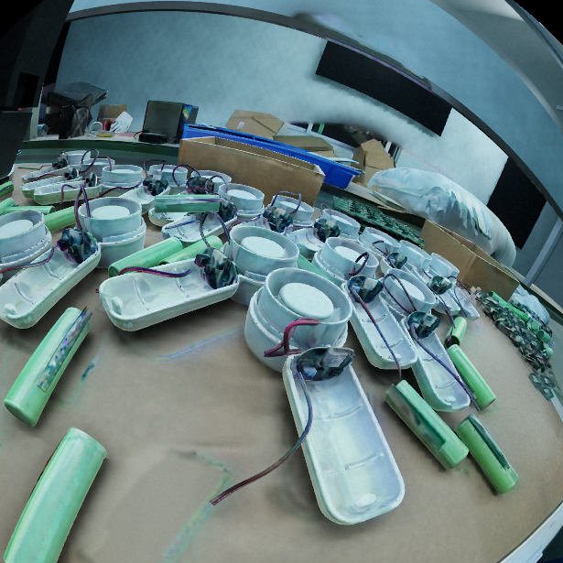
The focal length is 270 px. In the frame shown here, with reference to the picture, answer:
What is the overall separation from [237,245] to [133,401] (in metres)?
0.09

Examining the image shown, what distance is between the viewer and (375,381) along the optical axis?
0.12 metres

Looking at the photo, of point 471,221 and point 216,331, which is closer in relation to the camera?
point 216,331

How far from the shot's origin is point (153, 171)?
0.23 meters

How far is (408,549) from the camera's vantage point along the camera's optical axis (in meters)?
0.05

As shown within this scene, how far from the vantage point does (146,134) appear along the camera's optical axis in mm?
645

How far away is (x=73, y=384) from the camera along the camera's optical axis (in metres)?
0.07

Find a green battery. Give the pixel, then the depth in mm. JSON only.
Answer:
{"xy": [62, 483], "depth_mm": 37}

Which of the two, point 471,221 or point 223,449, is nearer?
point 223,449

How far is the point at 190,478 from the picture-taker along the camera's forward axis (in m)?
0.06

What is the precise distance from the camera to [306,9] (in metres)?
0.47

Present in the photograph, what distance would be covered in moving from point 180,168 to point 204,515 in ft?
0.97

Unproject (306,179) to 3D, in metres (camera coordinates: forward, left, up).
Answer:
(0.268, -0.026, 0.107)

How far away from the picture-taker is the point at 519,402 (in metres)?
0.14

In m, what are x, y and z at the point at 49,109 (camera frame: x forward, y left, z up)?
(0.617, 0.893, 0.715)

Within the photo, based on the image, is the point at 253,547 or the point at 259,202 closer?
the point at 253,547

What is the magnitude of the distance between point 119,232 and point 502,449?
261 millimetres

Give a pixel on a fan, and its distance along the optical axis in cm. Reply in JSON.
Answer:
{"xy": [286, 341], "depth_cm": 8.3}

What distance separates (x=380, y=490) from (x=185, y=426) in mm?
71
